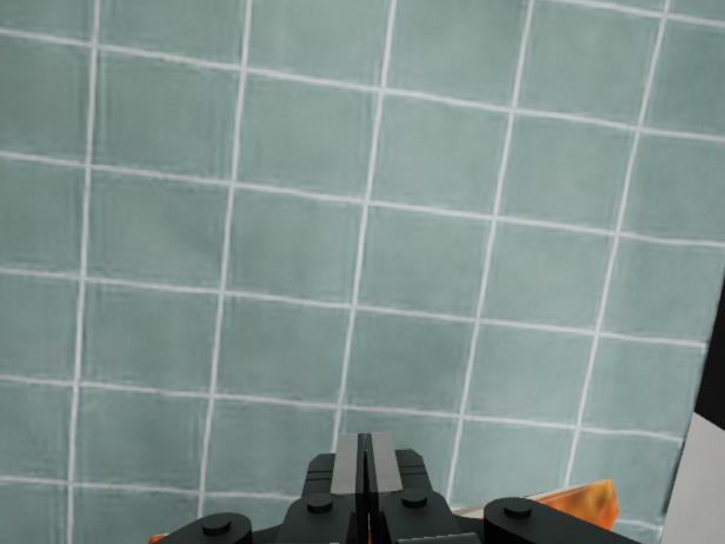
Prompt: I'd like the distance from the camera to point <39, 33>. Reply in plain English.
Response: About 18.8 cm from the camera.

Prompt: Estimate the real-world distance between point <723, 148> and point <592, 360>. Reply in plain English.
Response: My estimate is 9.2 cm.

Prompt: Report the depth value at point <31, 21>. Reply in plain English.
Response: It's 18.7 cm away.

